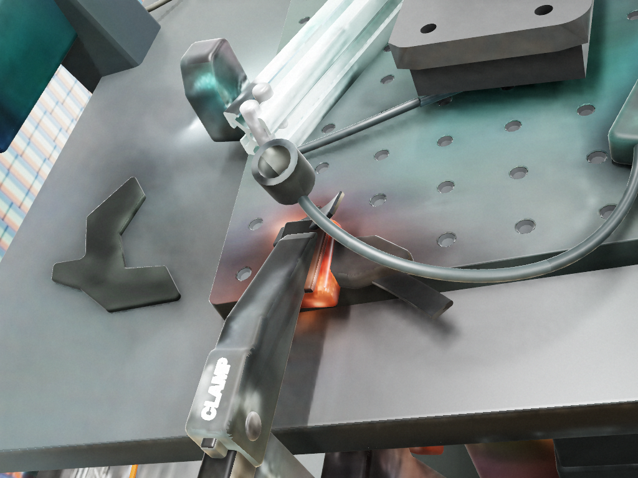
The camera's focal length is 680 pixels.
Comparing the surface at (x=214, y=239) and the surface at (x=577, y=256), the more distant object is the surface at (x=214, y=239).
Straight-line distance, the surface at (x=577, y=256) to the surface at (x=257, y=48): 10in.
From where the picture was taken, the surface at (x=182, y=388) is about 9in away.
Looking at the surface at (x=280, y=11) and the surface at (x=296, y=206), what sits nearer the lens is the surface at (x=296, y=206).
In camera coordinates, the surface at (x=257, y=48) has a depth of 15in.
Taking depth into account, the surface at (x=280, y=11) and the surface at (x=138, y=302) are 9in apart.
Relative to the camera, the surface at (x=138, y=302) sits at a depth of 11in.
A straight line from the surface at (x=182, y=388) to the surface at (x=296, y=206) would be 3in long.
